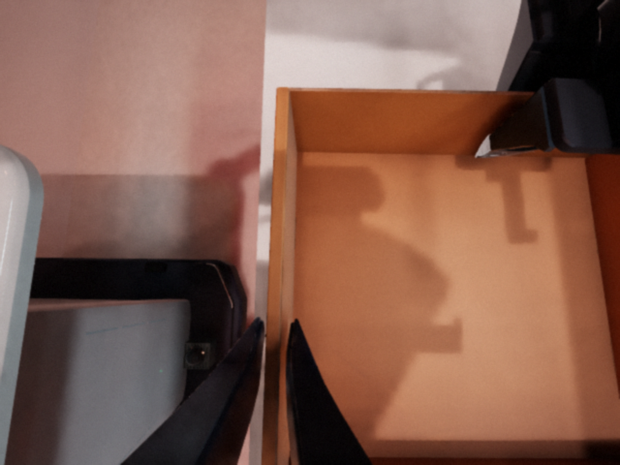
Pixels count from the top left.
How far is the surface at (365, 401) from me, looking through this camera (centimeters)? The depth is 14.8 centimeters.
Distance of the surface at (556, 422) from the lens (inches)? Roughly 5.8 inches.
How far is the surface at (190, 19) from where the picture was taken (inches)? About 41.8 inches from the camera.
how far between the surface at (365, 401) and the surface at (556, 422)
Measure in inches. Looks like 4.4 inches.
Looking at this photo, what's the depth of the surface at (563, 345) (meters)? Around 0.155 meters.
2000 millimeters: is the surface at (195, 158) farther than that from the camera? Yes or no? no
